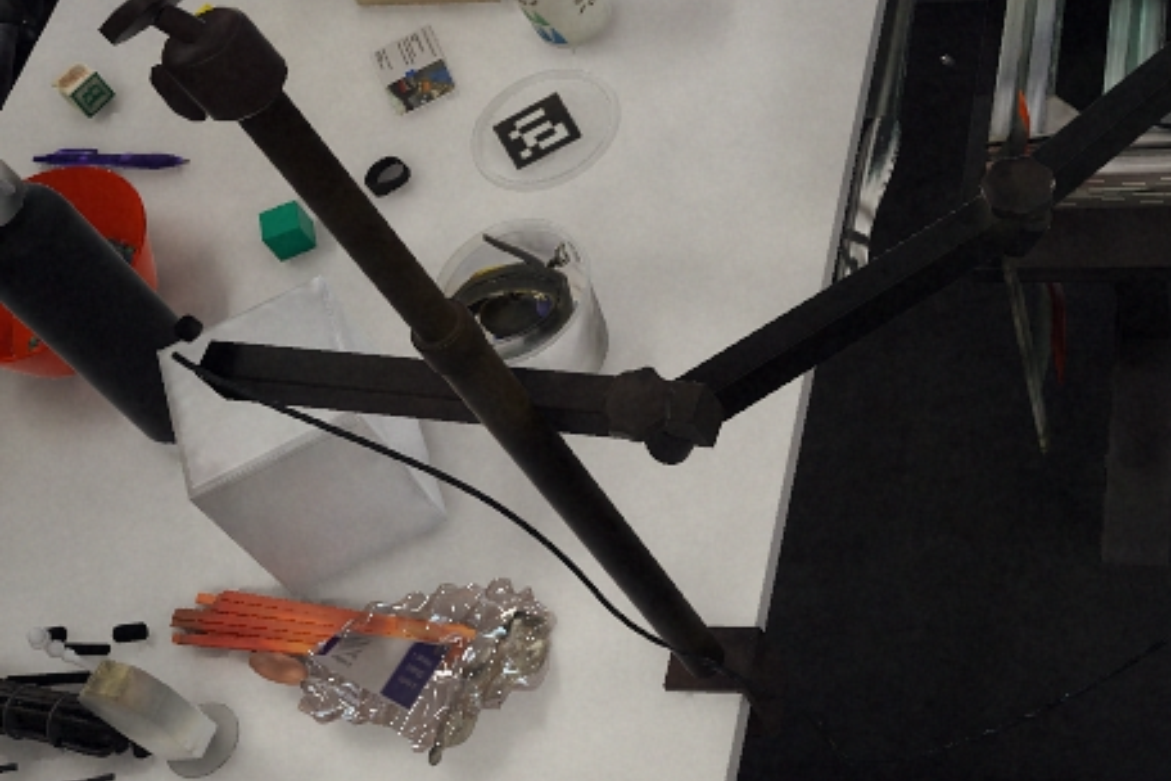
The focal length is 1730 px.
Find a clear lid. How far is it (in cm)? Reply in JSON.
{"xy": [530, 145], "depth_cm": 129.8}
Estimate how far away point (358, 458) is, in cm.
104.8
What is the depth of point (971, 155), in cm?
125.6
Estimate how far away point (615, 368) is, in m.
1.169
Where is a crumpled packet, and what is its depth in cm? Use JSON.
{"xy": [409, 658], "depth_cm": 105.1}
